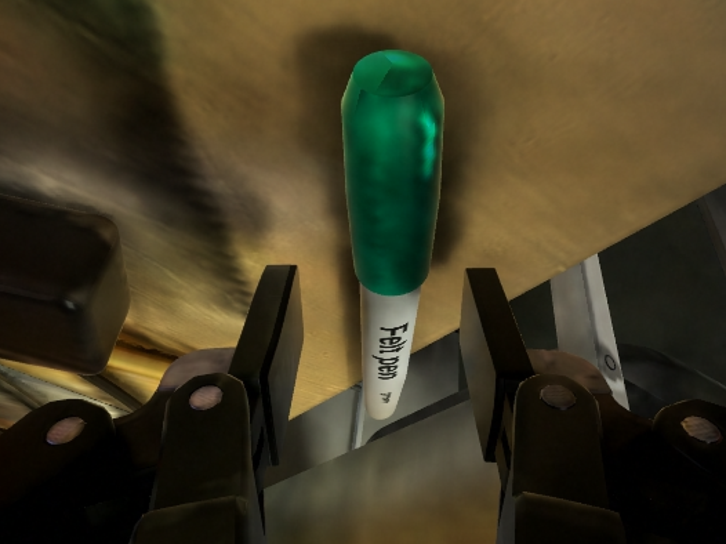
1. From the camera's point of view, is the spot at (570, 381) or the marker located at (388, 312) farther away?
The marker located at (388, 312).
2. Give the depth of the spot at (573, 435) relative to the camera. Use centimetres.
7.1 cm.
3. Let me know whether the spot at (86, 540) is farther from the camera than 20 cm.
No.
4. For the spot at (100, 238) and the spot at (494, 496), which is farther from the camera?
The spot at (494, 496).
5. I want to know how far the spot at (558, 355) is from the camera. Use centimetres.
9.4 cm.
